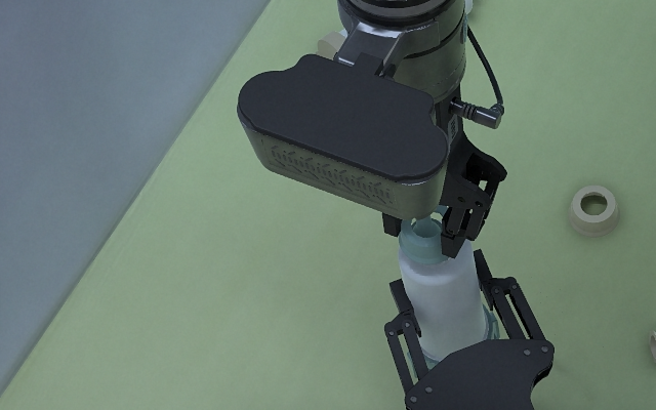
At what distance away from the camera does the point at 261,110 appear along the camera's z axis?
0.87 meters

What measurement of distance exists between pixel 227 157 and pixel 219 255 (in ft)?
0.26

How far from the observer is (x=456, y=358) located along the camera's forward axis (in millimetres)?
1117

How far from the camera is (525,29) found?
1428 millimetres

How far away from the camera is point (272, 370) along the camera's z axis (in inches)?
52.13

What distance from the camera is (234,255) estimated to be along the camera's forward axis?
4.494 ft

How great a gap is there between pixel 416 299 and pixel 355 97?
0.911 feet

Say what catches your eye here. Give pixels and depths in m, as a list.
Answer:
- beige coupler ring [609, 222]: 1.334 m

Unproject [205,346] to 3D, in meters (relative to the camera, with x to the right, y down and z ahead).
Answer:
(-0.084, 0.097, 1.339)

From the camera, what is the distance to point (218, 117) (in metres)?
1.43

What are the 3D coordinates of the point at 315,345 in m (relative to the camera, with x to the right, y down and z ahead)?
(-0.009, 0.096, 1.329)

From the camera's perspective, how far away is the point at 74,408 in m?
1.33

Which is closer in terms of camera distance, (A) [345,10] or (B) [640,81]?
(A) [345,10]

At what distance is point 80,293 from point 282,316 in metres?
0.15

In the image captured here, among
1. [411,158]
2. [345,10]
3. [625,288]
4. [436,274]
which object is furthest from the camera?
[625,288]

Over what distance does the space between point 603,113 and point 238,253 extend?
10.88 inches

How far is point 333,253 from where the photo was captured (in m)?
1.36
